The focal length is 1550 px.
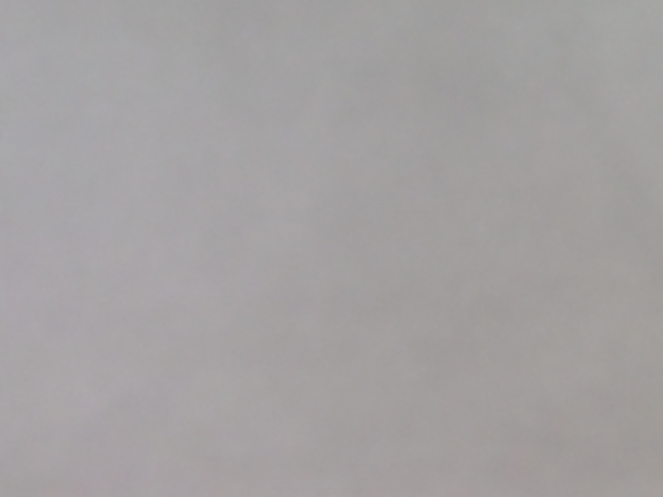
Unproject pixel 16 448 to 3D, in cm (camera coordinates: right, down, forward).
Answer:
(-1.5, 1.0, 7.8)

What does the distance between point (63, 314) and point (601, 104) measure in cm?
2.7

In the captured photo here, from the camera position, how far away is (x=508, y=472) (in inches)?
3.05

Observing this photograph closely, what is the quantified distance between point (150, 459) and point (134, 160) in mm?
16

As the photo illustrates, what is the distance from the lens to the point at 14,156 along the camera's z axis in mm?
70

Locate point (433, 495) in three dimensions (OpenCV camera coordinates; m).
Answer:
(0.005, 0.012, 0.078)

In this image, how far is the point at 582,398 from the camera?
75 millimetres

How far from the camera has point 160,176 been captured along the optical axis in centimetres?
7.1

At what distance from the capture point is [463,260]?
72mm

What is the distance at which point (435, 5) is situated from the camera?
0.07 m

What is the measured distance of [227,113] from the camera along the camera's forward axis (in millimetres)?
69

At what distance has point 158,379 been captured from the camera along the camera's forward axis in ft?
0.25

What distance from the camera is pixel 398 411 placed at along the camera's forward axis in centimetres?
7.6

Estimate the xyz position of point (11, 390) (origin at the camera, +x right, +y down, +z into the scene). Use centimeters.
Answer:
(-1.5, 0.7, 7.6)

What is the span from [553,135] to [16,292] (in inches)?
1.03
